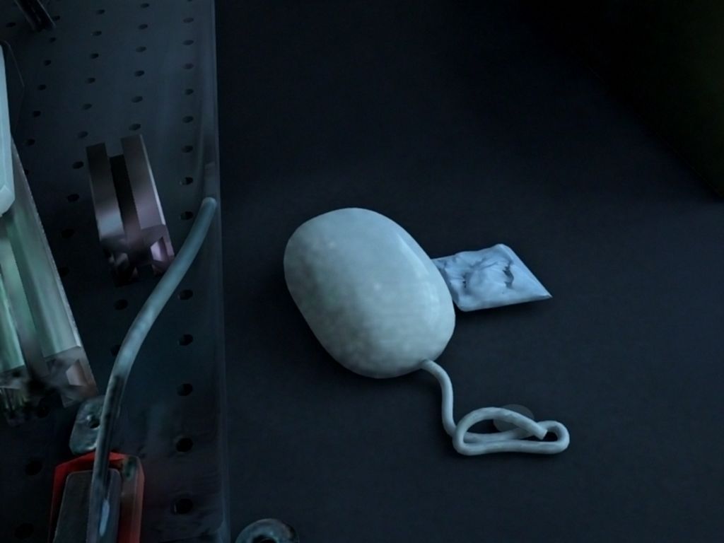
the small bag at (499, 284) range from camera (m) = 0.406
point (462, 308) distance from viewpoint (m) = 0.404
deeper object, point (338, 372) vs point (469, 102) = point (469, 102)
